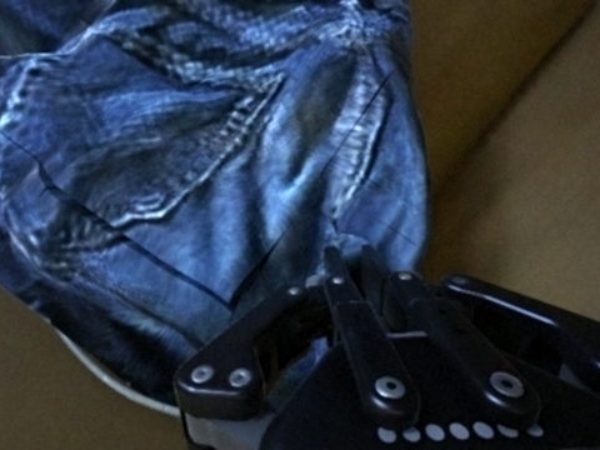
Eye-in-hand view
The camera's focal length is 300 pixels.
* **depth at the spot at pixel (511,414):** 2.5 in
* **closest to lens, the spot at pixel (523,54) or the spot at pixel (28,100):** the spot at pixel (28,100)
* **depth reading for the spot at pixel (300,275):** 7.1 in
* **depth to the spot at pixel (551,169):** 10.0 in
